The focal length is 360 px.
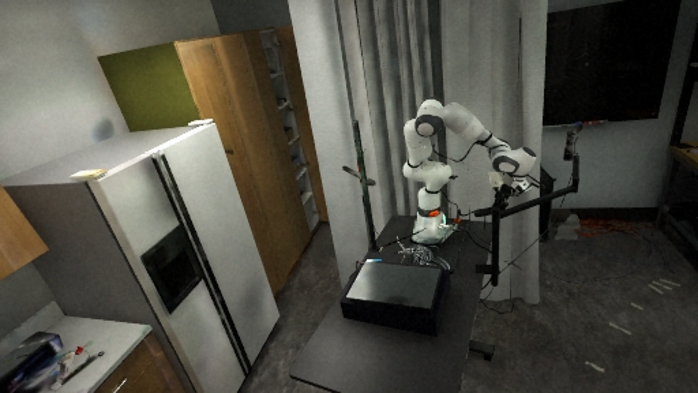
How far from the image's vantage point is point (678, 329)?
2.295 meters

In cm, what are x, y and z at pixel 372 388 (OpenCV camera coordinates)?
(8.2, 65.6, 123.1)

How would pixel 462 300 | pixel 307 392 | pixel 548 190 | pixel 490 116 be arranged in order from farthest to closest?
pixel 548 190 > pixel 307 392 > pixel 490 116 > pixel 462 300

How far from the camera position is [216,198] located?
2.167 meters

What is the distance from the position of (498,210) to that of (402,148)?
3.632 ft

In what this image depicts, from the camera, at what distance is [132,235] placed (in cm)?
162.2

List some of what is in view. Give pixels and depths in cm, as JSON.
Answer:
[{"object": "kitchen drawer", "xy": [134, 370], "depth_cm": 177.0}, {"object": "laptop", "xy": [402, 289], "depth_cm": 143.8}, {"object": "black box", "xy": [420, 318], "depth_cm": 136.3}, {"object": "tall wooden cabinet", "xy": [278, 161], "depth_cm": 318.8}]

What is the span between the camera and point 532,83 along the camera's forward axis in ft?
6.336

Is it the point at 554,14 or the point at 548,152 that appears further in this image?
the point at 548,152

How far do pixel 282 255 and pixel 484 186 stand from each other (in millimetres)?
1814

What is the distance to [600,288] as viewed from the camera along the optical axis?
2690mm

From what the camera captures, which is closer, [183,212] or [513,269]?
[183,212]

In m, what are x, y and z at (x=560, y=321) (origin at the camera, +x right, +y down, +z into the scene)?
(1.473, 0.867, 2.496)

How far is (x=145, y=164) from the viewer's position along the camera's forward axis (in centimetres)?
169.3

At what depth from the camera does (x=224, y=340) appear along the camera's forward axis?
221.0cm

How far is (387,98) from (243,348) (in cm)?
187.4

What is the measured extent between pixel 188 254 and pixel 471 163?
179.2 centimetres

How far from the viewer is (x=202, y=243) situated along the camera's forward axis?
204.7 centimetres
